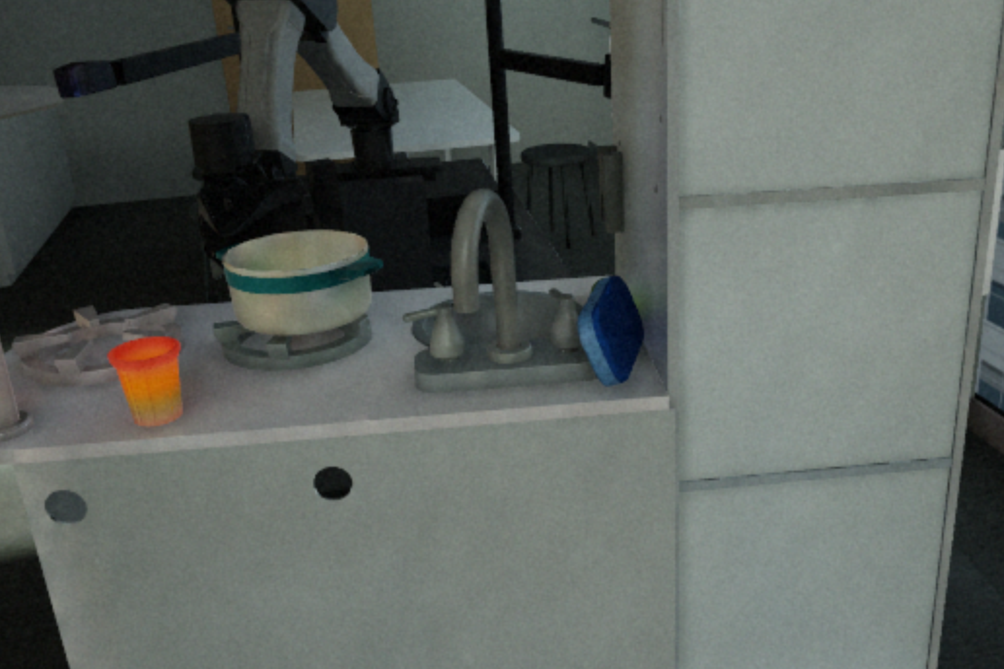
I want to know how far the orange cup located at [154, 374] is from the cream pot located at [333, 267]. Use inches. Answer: The distance is about 6.7 inches.
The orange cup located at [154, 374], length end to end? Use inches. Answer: Maybe 2.7 inches.
